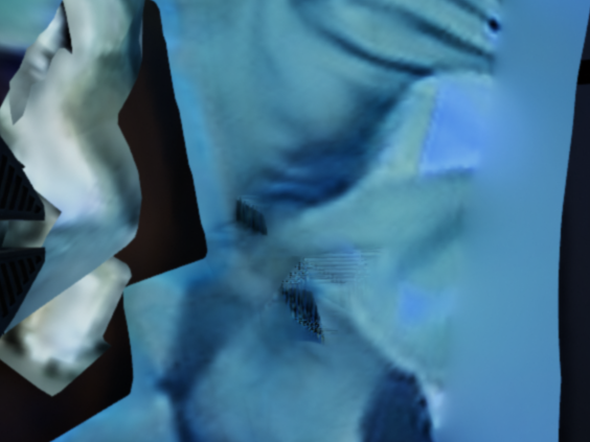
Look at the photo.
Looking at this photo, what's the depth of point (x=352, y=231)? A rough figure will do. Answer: ~12 inches.
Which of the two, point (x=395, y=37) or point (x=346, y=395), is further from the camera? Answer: Point (x=395, y=37).
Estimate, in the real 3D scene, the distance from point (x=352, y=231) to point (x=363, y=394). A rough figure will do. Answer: ~3 inches.
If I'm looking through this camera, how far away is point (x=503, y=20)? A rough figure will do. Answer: ~14 inches.
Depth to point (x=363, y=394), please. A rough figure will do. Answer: ~10 inches.
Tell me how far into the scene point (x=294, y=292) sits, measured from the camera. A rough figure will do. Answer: ~10 inches.
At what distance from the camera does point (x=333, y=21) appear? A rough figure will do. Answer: ~13 inches.
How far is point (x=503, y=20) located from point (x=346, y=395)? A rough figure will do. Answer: ~8 inches.
